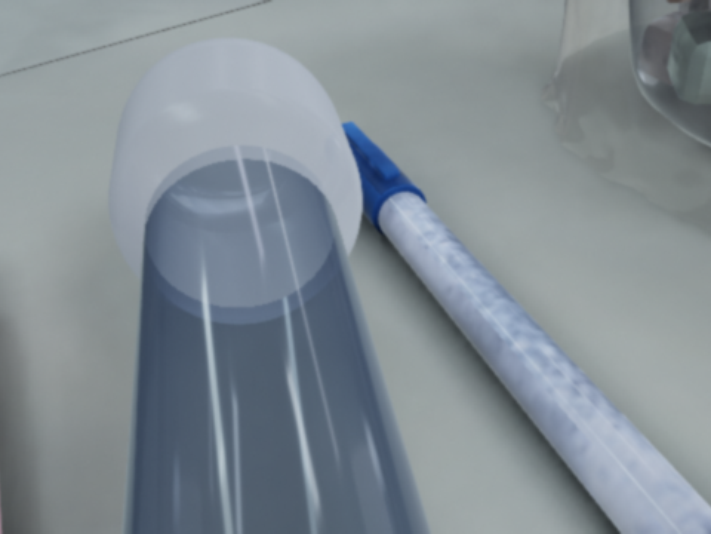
Q1. Is it the case that the spot at pixel [470, 285] is closer to the camera than the spot at pixel [704, 436]?
(1) No (2) Yes
A1. (1) No

Q2. From where the camera is, is the spot at pixel [71, 459] the more distant one compared to the spot at pixel [385, 276]?
(1) Yes (2) No
A2. (2) No

Q3. does the spot at pixel [605, 218] exceed 0.3 m in distance from the camera
(1) Yes (2) No
A3. (2) No

Q4. how far away is the spot at pixel [539, 98] from the camera in this shot
(1) 0.235 m (2) 0.337 m (3) 0.164 m
A4. (1) 0.235 m

